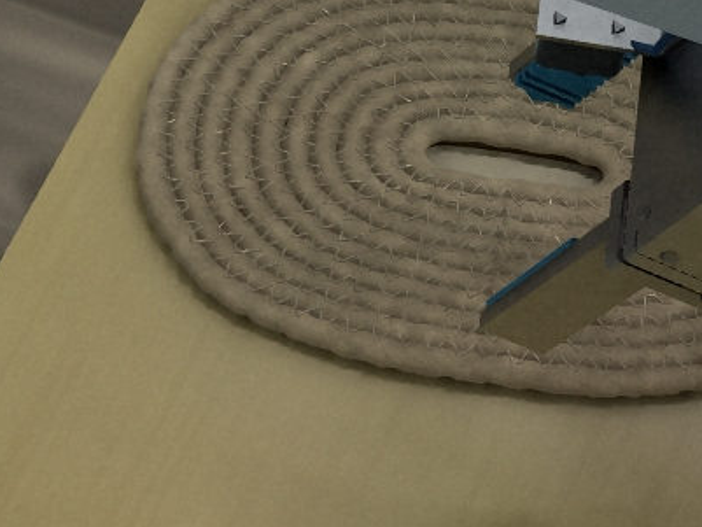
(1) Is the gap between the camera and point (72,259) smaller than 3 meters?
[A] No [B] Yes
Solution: [B]
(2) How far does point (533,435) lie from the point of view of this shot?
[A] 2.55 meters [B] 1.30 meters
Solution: [B]
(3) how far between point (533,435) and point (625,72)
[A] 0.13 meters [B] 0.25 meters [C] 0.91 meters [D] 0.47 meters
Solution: [A]
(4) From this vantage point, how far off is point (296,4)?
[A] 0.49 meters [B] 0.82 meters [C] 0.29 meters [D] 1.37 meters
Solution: [D]
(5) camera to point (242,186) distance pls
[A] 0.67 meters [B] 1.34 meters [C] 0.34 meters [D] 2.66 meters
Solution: [B]
